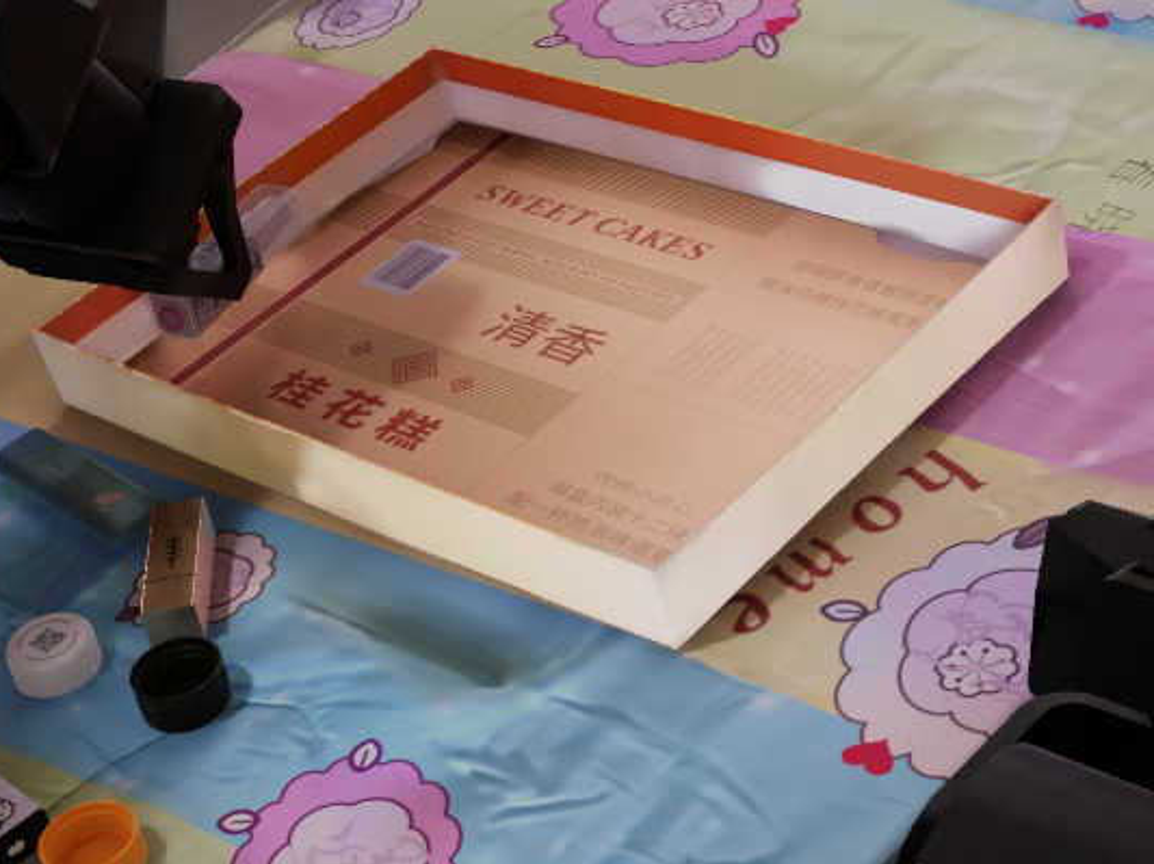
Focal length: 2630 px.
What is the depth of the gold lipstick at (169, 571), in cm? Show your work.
Real size: about 2.4 cm
Edges: (145, 569), (211, 575)
Size in the image = sqrt((211 - 145)^2 + (575 - 569)^2) = 66 px
Depth = focal length * real size / size in the image = 2630 * 2.4 / 66 = 95.6 cm
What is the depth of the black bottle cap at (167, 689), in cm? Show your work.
Real size: about 3.0 cm
Edges: (136, 700), (226, 669)
Size in the image = sqrt((226 - 136)^2 + (700 - 669)^2) = 95 px
Depth = focal length * real size / size in the image = 2630 * 3.0 / 95 = 83.1 cm
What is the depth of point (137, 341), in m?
1.018
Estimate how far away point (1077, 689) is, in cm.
56.6
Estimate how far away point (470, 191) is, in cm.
106.5
